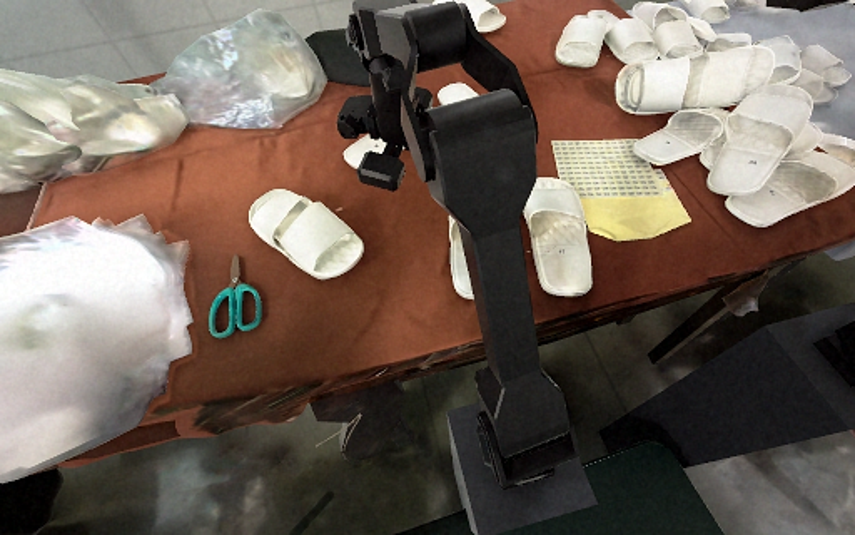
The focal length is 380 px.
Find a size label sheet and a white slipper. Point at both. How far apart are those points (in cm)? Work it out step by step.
Size label sheet: pixel (605, 159), depth ≈ 72.6 cm
White slipper: pixel (748, 152), depth ≈ 65.5 cm
Gap across the image ≈ 21.7 cm
Depth gap = 72.6 - 65.5 = 7.1 cm
Straight-line distance = √(gap across the image² + depth gap²) = √(21.7² + 7.1²) = 22.8 cm
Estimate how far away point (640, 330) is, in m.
1.327
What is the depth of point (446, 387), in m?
1.266
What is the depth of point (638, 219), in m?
0.639
